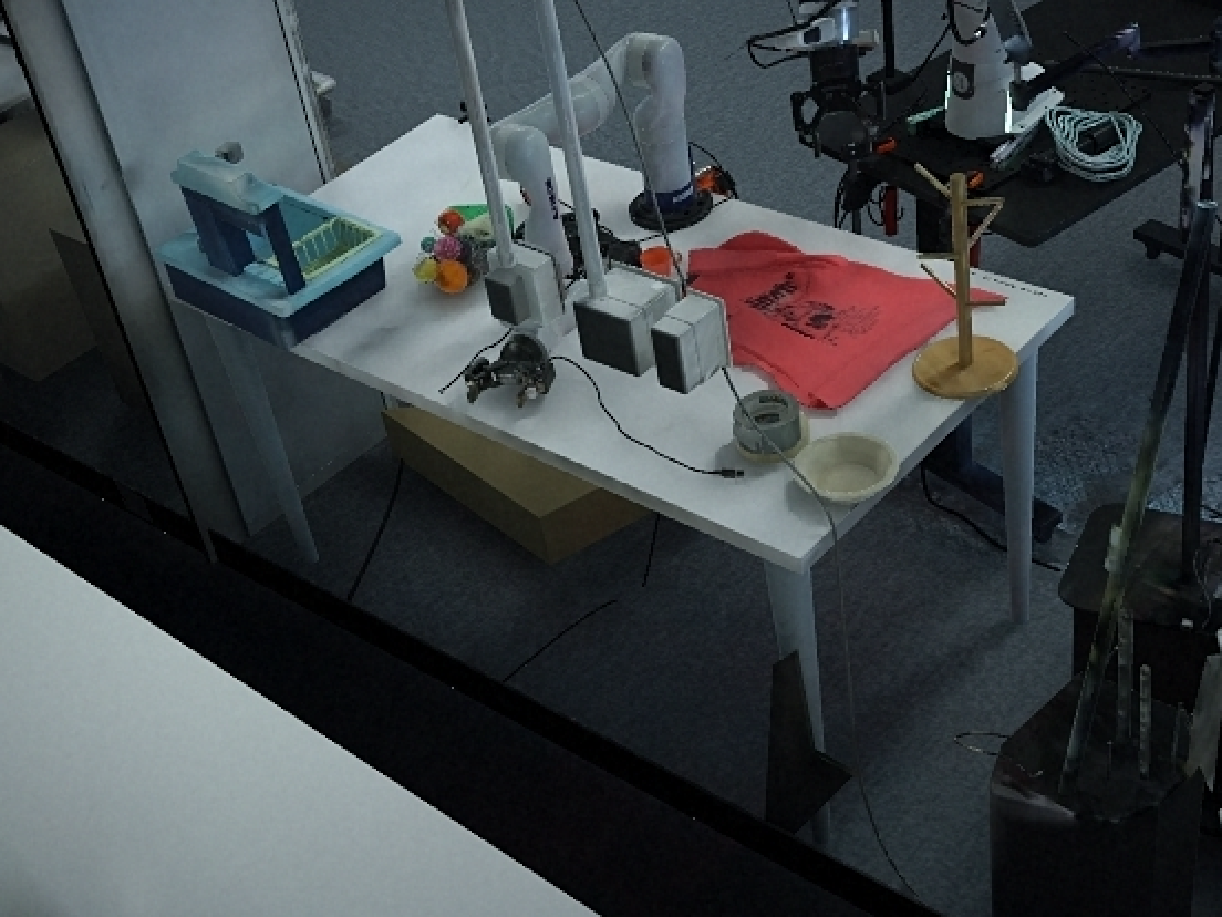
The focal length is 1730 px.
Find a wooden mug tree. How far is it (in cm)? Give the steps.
Pixel: (944, 359)
Endpoints: (964, 400), (967, 192)
Size in the image = sqrt((967 - 964)**2 + (400 - 192)**2) = 208 px
Actual size ~ 32.8 cm
Distance = focal length * actual size / size in the image = 1730 * 32.8 / 208 = 272.8 cm
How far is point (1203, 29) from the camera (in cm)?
338.1
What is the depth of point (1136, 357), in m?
3.934
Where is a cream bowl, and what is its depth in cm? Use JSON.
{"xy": [860, 461], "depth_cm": 263.7}
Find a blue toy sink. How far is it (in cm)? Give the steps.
Pixel: (229, 286)
Endpoints: (188, 209), (357, 305)
Size in the image = sqrt((357 - 188)**2 + (305 - 209)**2) = 194 px
Actual size ~ 34.6 cm
Distance = focal length * actual size / size in the image = 1730 * 34.6 / 194 = 308.5 cm
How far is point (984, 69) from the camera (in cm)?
304.4
